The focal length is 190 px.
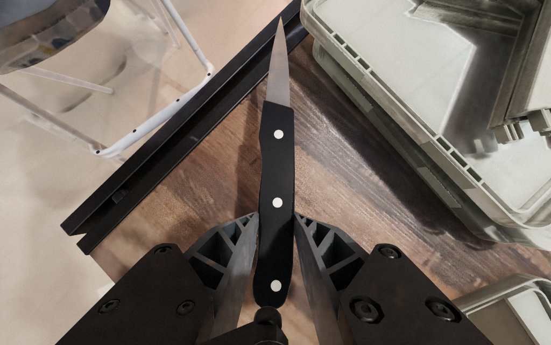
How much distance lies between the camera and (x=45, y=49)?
382 millimetres

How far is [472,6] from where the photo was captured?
0.476 ft

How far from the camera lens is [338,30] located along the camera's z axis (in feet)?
0.52

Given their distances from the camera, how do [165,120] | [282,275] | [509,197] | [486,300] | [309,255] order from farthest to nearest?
[165,120]
[486,300]
[509,197]
[282,275]
[309,255]

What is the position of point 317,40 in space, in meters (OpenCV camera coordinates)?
(0.036, -0.112, 0.159)

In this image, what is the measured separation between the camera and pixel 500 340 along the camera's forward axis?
0.414 feet

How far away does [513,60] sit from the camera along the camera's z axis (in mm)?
123

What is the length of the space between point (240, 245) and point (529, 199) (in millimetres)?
202

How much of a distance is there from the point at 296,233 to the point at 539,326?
24.5cm

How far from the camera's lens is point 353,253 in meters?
0.07

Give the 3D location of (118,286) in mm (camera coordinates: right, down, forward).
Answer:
(-35, 26, 42)

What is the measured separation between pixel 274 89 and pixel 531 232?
0.697ft

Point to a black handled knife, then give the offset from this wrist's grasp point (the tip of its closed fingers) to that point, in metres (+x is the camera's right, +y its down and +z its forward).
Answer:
(281, 200), offset (0.003, -0.010, -0.009)

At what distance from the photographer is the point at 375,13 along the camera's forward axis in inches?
6.33

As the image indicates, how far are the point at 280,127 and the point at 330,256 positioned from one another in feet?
0.25

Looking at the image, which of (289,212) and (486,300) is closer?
(289,212)

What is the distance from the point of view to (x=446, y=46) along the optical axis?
0.15 meters

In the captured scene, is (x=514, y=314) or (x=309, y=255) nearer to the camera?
(x=309, y=255)
